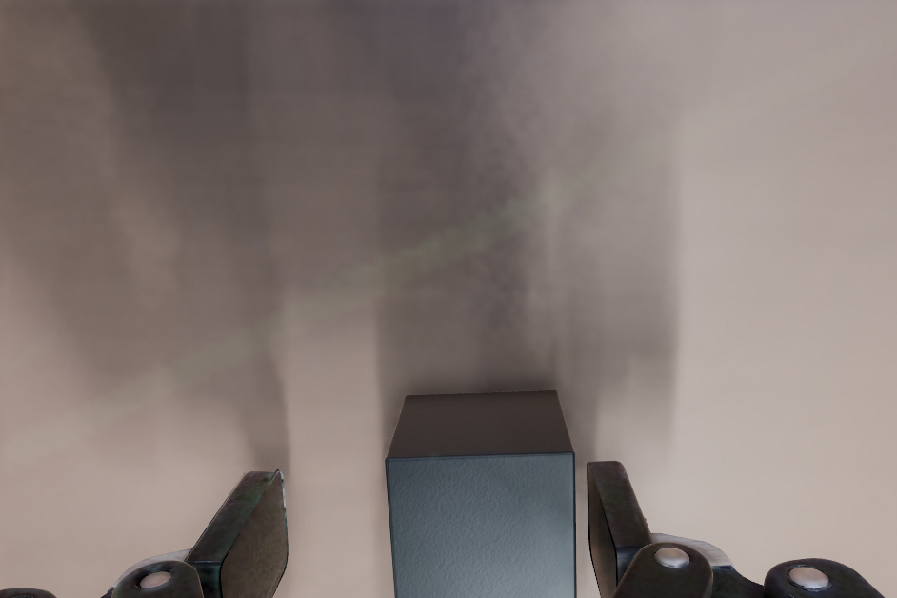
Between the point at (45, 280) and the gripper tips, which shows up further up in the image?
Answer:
the point at (45, 280)
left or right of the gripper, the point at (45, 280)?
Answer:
left
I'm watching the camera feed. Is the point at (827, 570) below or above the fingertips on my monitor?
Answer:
below
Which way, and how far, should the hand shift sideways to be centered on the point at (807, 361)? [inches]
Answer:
right by 3.3 in
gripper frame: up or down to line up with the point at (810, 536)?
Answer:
down
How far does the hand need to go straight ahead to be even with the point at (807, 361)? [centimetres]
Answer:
about 1.2 cm
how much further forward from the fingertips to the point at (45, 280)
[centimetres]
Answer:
about 1.2 cm
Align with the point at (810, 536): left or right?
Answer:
right
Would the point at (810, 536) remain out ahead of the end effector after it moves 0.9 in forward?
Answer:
no
